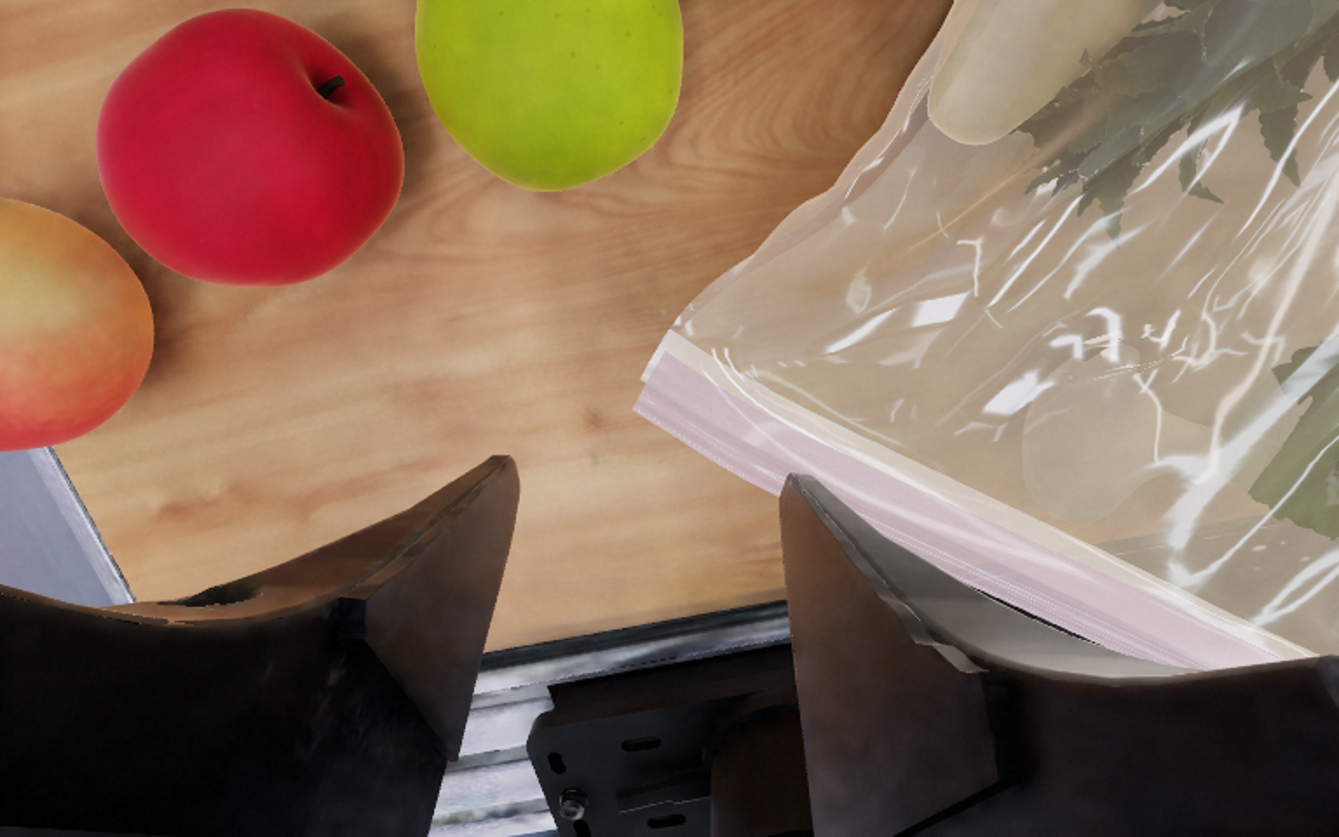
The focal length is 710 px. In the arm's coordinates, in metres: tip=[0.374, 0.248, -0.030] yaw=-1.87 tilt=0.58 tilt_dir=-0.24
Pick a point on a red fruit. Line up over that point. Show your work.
Red fruit: pixel (237, 178)
Spot straight below the gripper: (659, 426)
Offset right in the picture ≈ -0.108 m
Offset up in the picture ≈ 0.048 m
Picture right, in the arm's axes = (cos(yaw), sin(yaw)) = (cos(-1.87), sin(-1.87)) = (-0.295, -0.956)
Picture up, in the arm's axes = (-sin(yaw), cos(yaw)) = (0.956, -0.295)
Move = offset right × picture right + offset up × picture up = -0.108 × (-0.295, -0.956) + 0.048 × (0.956, -0.295) = (0.078, 0.089) m
Target = tip + move = (0.374, 0.248) + (0.078, 0.089) = (0.452, 0.337) m
Length of the move = √(0.078² + 0.089²) = 0.118 m
Lined up before the move (within 0.02 m)? 0.118 ≥ 0.02, so no
